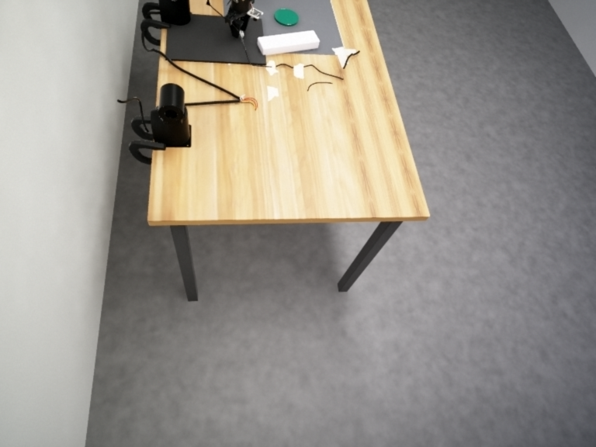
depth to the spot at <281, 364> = 1.58 m
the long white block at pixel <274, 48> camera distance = 1.31 m
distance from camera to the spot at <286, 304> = 1.70 m
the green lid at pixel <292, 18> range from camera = 1.42 m
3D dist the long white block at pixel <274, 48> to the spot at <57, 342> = 1.09 m
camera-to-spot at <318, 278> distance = 1.77 m
